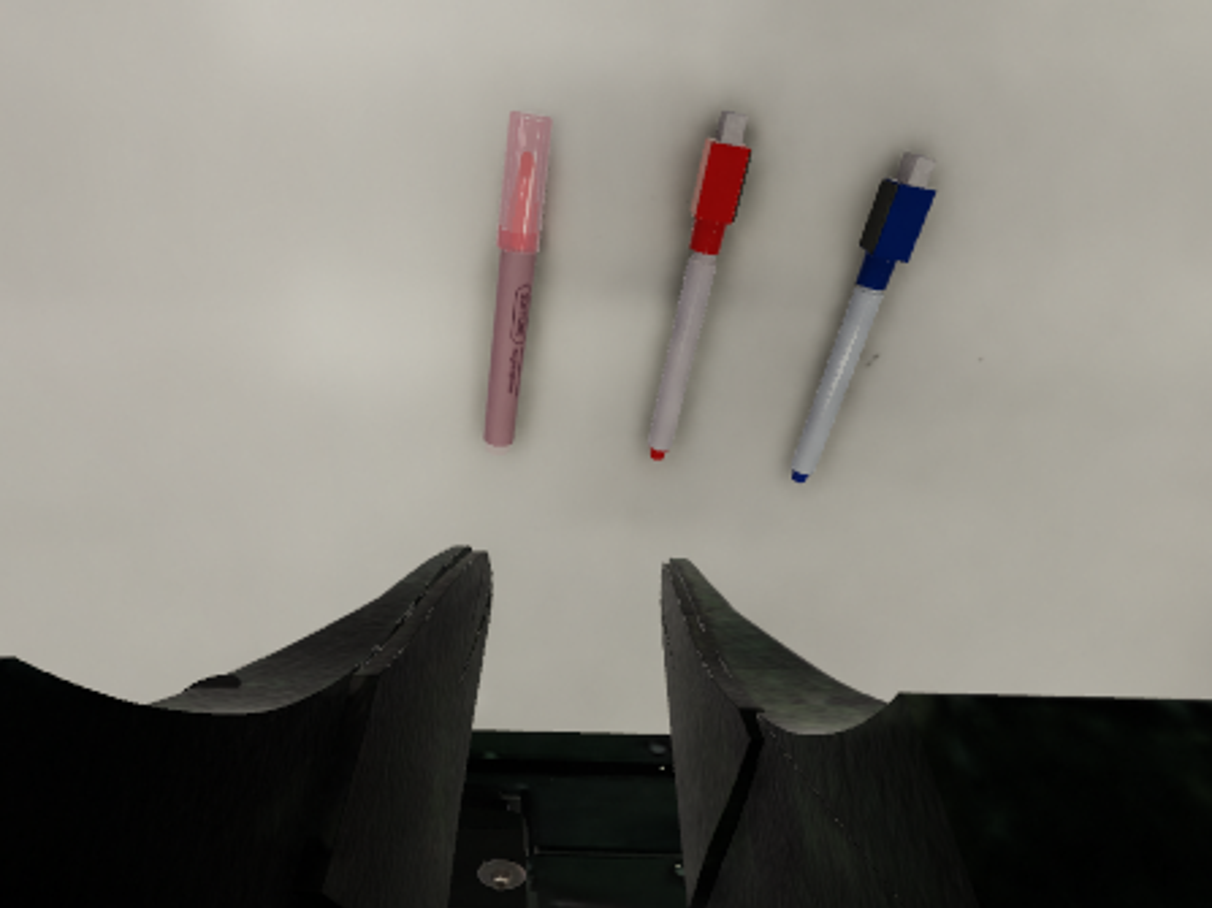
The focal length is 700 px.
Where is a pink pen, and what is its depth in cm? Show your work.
Pixel: (508, 353)
Edges: (499, 454), (518, 254)
Size in the image = √((518 - 499)² + (454 - 254)²) = 201 px
Physical size ≈ 7.2 cm
Depth = focal length · physical size / size in the image = 700 · 7.2 / 201 = 25.1 cm
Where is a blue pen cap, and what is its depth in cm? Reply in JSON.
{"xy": [904, 196], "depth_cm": 20.8}
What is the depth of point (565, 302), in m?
0.239
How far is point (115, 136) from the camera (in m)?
0.216
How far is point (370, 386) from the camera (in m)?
0.256
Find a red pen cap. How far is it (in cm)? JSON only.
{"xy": [706, 210], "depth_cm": 21.1}
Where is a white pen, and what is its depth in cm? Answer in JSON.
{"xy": [706, 269], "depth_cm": 22.3}
